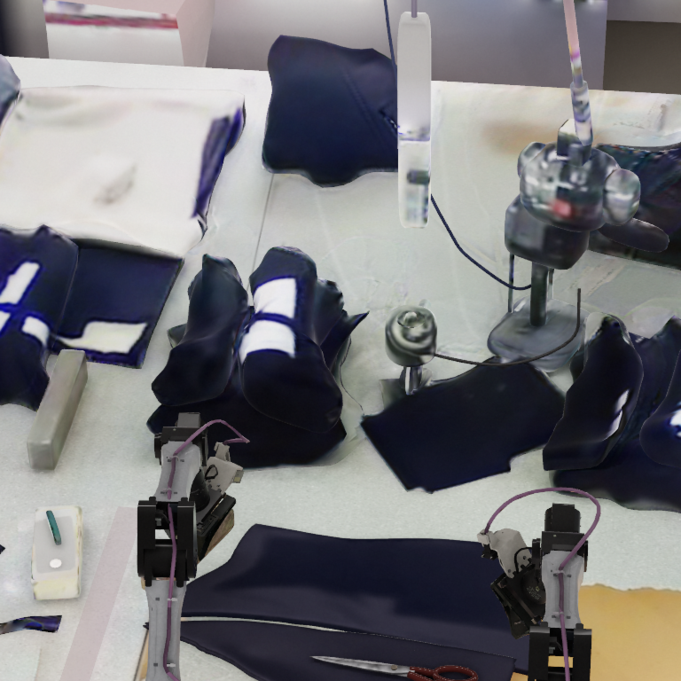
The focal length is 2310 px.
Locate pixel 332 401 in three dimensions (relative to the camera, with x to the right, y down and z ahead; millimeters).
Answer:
(-16, 112, 4253)

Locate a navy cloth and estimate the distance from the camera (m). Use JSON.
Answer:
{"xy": [340, 144], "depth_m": 5.027}

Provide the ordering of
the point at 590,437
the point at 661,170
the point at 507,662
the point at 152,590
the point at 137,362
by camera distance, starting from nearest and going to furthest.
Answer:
the point at 152,590, the point at 507,662, the point at 590,437, the point at 137,362, the point at 661,170

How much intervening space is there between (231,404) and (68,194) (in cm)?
80.4

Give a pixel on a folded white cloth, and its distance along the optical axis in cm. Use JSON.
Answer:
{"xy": [67, 138], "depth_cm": 504.9}

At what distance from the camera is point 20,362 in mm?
4486

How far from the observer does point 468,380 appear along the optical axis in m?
4.496

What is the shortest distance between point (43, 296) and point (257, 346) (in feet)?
1.848

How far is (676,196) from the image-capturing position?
484.4 cm

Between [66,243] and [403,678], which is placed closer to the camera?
[403,678]

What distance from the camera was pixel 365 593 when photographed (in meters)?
4.051

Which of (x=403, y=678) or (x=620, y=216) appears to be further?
(x=620, y=216)

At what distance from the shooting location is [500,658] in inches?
154.49

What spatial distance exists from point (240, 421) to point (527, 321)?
2.175ft

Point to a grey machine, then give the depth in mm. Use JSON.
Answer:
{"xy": [578, 197], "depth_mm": 4286}

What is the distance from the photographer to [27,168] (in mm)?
4946

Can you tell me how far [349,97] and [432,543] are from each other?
1300mm

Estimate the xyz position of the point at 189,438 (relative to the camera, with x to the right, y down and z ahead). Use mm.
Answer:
(-251, 163, 3829)

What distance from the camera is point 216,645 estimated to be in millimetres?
3966

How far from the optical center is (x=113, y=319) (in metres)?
4.648
